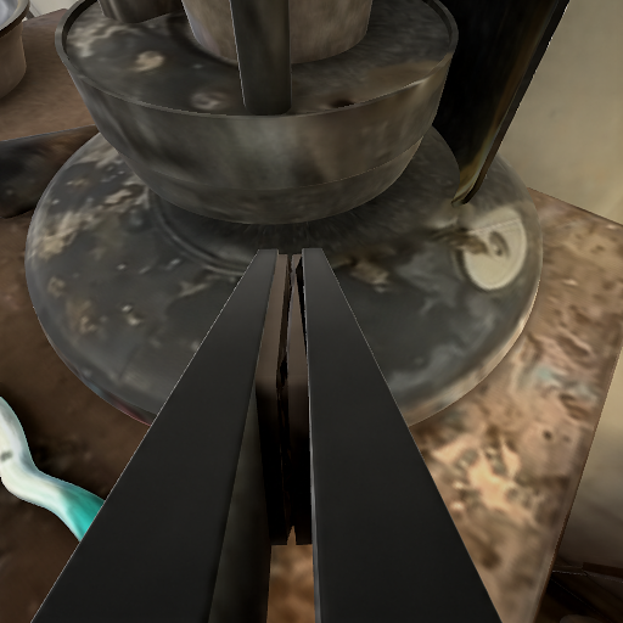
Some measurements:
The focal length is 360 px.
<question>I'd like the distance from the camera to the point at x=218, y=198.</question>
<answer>approx. 10.6 cm</answer>
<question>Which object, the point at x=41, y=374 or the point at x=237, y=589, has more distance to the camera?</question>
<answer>the point at x=41, y=374</answer>
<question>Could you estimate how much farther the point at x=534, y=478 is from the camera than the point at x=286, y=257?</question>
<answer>approx. 4.3 cm</answer>
